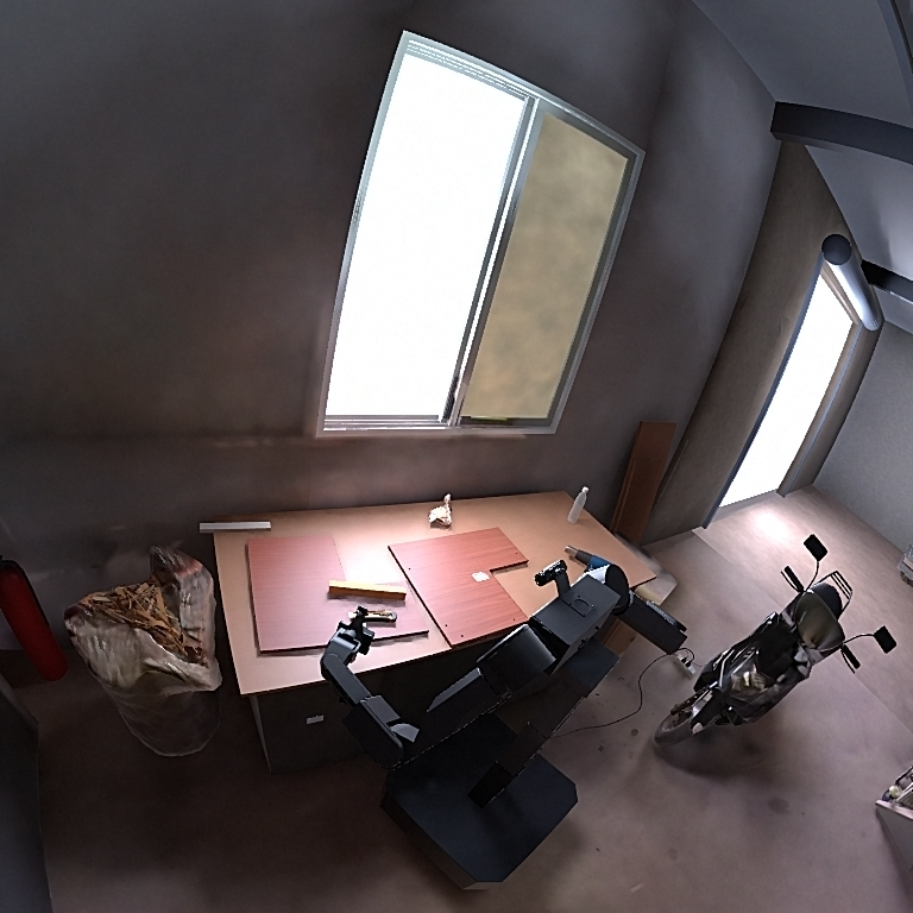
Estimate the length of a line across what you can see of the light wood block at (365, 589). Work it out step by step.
Physical span ≈ 26.0 cm
Edge pixels: (329, 586), (406, 594)
Apparent span = √((406 − 329)² + (594 − 586)²) = 77 px
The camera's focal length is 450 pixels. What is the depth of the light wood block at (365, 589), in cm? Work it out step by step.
Distance from the camera = focal length × physical span / apparent span = 450 × 26.0 / 77 = 151.9 cm
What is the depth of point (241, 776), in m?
1.371
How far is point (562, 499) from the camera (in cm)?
243.8
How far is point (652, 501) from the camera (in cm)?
304.0
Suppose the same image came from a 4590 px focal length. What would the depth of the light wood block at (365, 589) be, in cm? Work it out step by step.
Distance from the camera = focal length × physical span / apparent span = 4590 × 26.0 / 77 = 1549.9 cm
